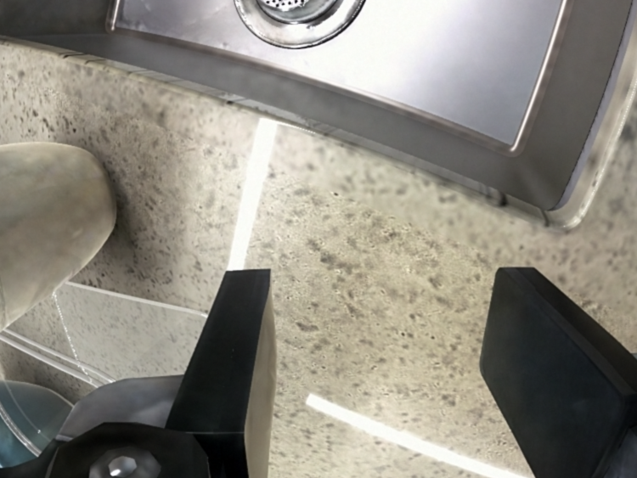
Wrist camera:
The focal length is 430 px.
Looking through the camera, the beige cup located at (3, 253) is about 14 centimeters away.
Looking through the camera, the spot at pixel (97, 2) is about 32 centimeters away.
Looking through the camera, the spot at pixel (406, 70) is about 29 centimeters away.
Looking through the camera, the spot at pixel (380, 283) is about 19 centimeters away.
